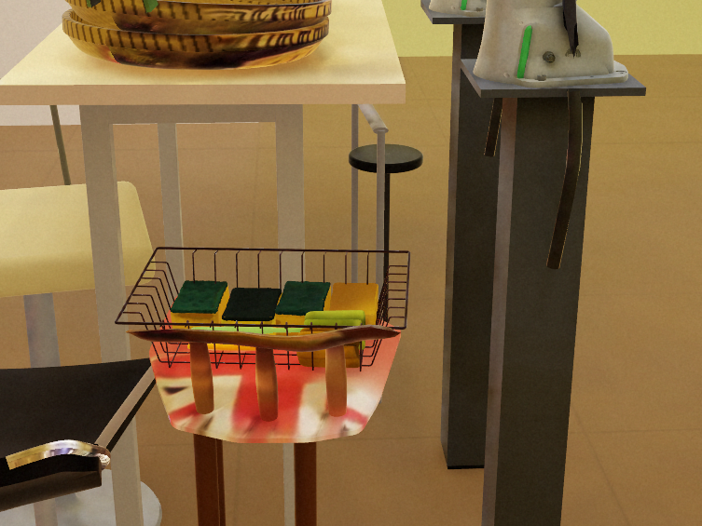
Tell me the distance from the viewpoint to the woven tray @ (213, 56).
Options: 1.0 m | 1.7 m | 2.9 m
1.7 m

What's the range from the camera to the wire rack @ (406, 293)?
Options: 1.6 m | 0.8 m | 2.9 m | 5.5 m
1.6 m

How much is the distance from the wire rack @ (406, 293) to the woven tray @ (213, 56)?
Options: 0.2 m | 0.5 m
0.5 m

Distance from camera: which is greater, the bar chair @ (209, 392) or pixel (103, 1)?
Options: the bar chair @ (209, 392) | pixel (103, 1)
pixel (103, 1)

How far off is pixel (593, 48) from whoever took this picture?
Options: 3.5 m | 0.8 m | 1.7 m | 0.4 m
1.7 m

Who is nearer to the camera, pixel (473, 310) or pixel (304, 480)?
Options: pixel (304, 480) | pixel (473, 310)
pixel (304, 480)

